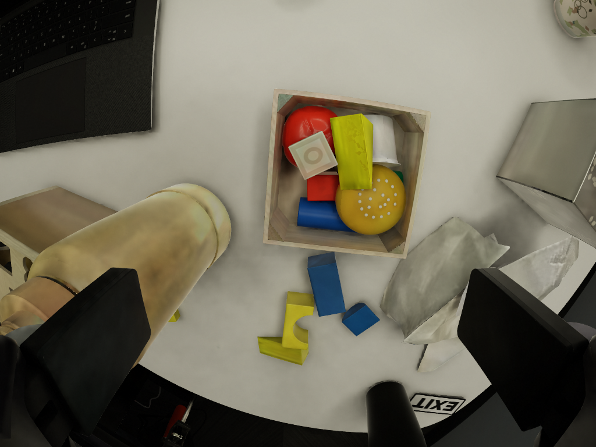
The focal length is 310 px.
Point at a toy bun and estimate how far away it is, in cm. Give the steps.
Location: (366, 212)
Edge pixels: (341, 219), (402, 183)
Size in pixels = √((402 − 341)² + (219 − 183)²) = 71 px
Real size ≈ 6.4 cm
Depth = focal length × real size / size in pixels = 310 × 6.4 / 71 = 27.9 cm
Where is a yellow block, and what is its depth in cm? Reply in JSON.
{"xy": [301, 304], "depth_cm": 32.0}
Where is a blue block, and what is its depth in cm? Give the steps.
Location: (323, 272)
Edge pixels: (319, 254), (331, 314)
Size in pixels = √((331 − 319)² + (314 − 254)²) = 61 px
Real size ≈ 6.6 cm
Depth = focal length × real size / size in pixels = 310 × 6.6 / 61 = 33.5 cm
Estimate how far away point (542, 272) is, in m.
0.209
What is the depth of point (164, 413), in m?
1.465
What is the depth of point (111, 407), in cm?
38.8
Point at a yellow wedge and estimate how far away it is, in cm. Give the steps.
Location: (353, 146)
Edge pixels: (350, 114), (361, 189)
Size in pixels = √((361 − 350)² + (189 − 114)²) = 76 px
Real size ≈ 6.2 cm
Depth = focal length × real size / size in pixels = 310 × 6.2 / 76 = 25.3 cm
